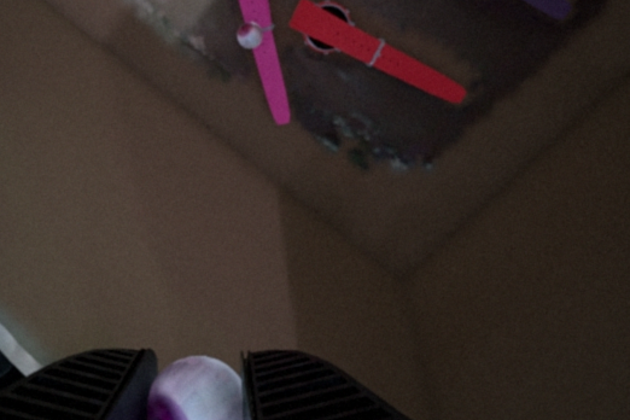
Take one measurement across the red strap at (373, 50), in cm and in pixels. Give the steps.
Real span ≈ 14.6 cm
Edges: (294, 11), (464, 96)
Apparent span = sqrt((464 - 294)^2 + (96 - 11)^2) = 190 px
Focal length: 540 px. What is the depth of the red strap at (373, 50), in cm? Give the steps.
Depth = focal length * real span / apparent span = 540 * 14.6 / 190 = 41.5 cm
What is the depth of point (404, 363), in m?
0.342
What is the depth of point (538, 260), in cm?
33.3
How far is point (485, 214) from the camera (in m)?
0.433
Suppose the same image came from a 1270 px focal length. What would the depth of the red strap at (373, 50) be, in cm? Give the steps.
Depth = focal length * real span / apparent span = 1270 * 14.6 / 190 = 97.6 cm
